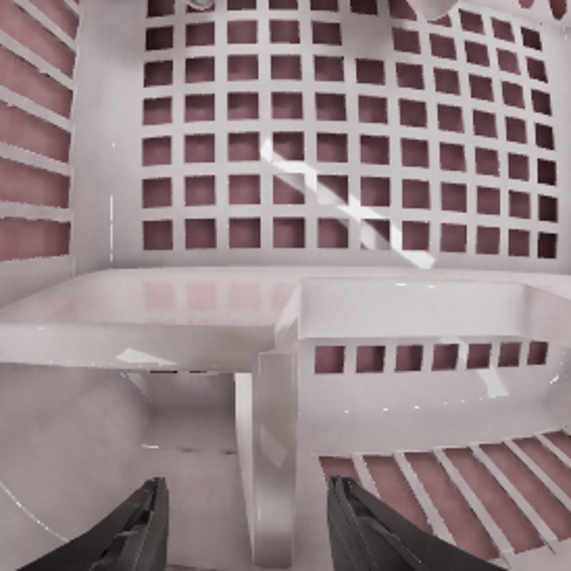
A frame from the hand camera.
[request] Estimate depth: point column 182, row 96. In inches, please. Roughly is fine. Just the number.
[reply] 7
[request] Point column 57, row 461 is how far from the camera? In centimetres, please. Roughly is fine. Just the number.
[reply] 13
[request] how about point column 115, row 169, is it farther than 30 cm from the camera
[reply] No
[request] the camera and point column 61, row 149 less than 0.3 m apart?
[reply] Yes
